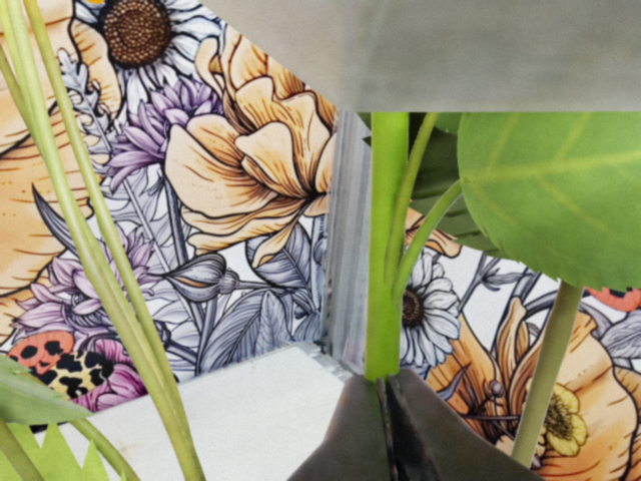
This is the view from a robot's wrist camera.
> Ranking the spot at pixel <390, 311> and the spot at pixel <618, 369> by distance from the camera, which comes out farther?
The spot at pixel <618, 369>.
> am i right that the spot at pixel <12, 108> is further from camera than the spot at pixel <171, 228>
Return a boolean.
False
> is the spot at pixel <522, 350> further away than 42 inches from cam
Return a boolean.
False
